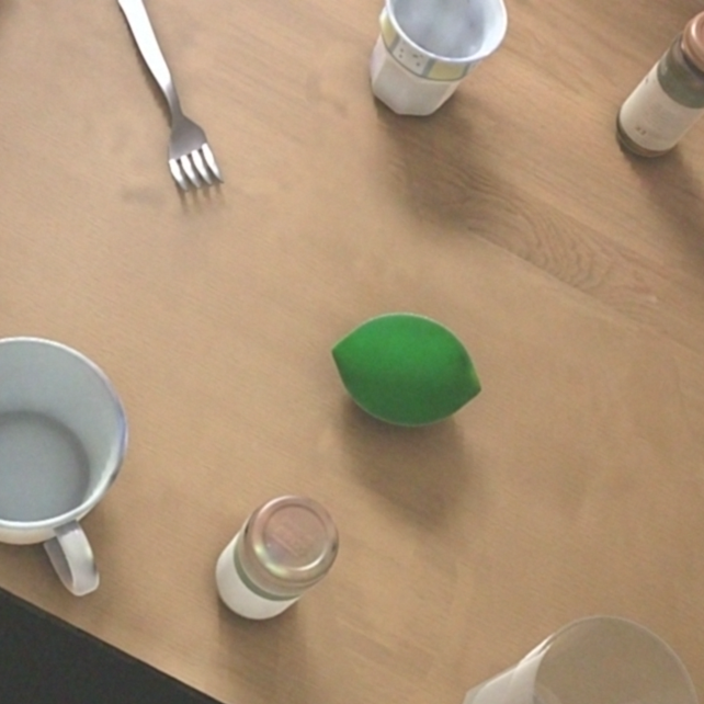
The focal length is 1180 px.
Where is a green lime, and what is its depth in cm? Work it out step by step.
Pixel: (398, 378)
Edges: (352, 397), (461, 342)
Span in pixels = sqrt((461 - 352)^2 + (397 - 342)^2) = 122 px
True span: about 7.3 cm
Depth = focal length * true span / span in pixels = 1180 * 7.3 / 122 = 70.6 cm
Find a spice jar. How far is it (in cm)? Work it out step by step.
Pixel: (661, 91)
Edges: (643, 80), (695, 121)
Span in pixels = sqrt((695 - 643)^2 + (121 - 80)^2) = 66 px
True span: about 4.6 cm
Depth = focal length * true span / span in pixels = 1180 * 4.6 / 66 = 82.2 cm
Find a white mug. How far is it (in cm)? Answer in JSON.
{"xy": [35, 470], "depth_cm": 68.6}
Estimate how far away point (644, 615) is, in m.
0.741
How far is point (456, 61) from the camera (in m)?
0.760
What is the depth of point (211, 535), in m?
0.701
